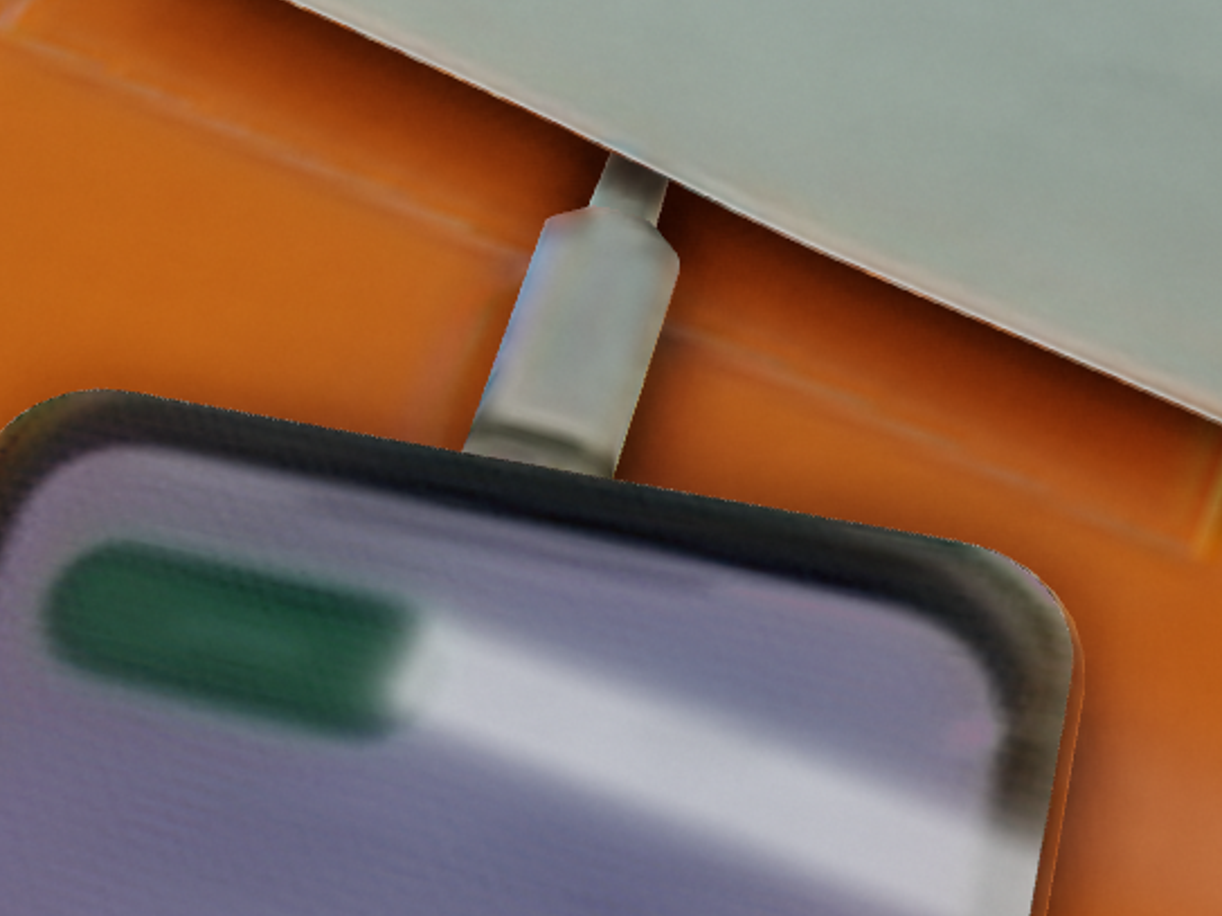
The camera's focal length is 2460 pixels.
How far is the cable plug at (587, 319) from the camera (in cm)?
18.4
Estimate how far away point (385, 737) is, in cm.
16.8
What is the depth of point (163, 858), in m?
0.166
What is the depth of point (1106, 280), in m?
0.181
